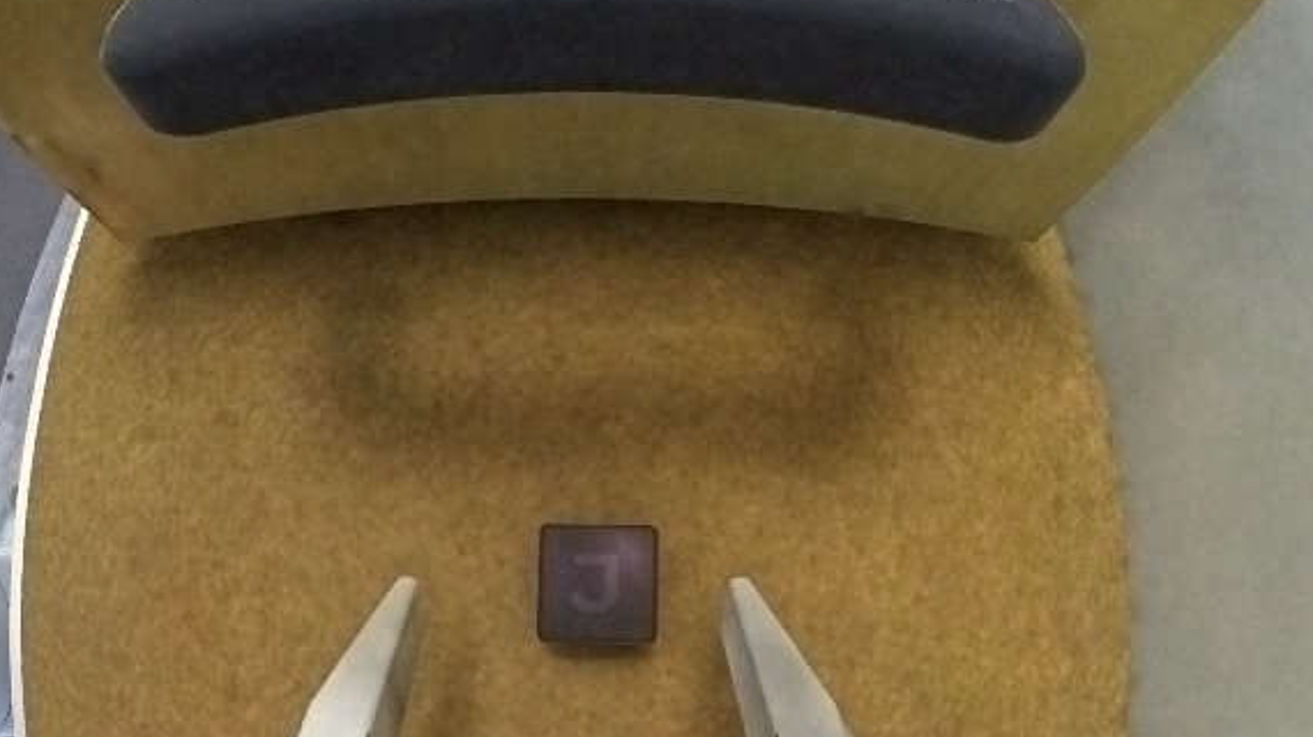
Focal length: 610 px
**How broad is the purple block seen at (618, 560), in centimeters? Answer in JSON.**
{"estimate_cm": 3.2}

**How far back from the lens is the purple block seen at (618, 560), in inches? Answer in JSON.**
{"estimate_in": 6.2}

